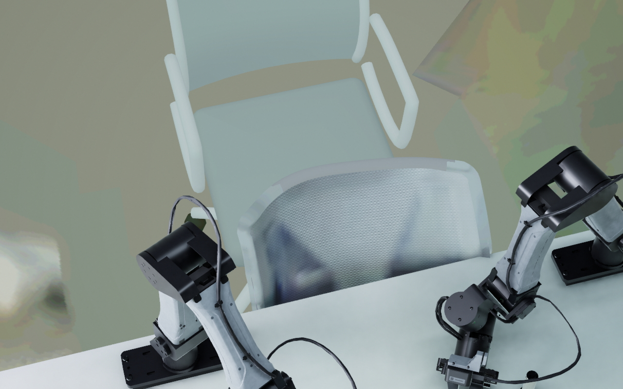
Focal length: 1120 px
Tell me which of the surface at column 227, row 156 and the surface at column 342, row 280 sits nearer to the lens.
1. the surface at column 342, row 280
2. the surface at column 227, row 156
1

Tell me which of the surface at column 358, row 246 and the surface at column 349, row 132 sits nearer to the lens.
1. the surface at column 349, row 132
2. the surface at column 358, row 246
2

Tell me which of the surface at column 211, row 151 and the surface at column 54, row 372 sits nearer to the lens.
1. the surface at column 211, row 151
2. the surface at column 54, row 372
2

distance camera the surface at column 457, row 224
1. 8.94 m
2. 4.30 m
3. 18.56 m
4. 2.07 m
4

